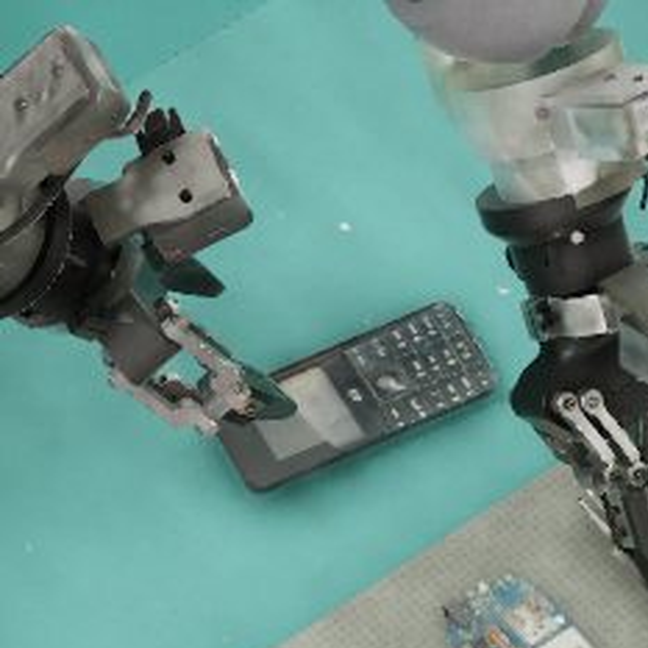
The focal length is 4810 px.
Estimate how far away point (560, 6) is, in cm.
198.3
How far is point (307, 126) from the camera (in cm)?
225.9
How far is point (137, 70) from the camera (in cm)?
227.3
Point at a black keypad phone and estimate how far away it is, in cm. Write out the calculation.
Pixel: (346, 418)
Edge pixels: (222, 452), (478, 343)
Size in pixels = sqrt((478 - 222)**2 + (452 - 343)**2) = 278 px
Actual size ~ 12.7 cm
Depth = focal length * actual size / size in pixels = 4810 * 12.7 / 278 = 219.7 cm
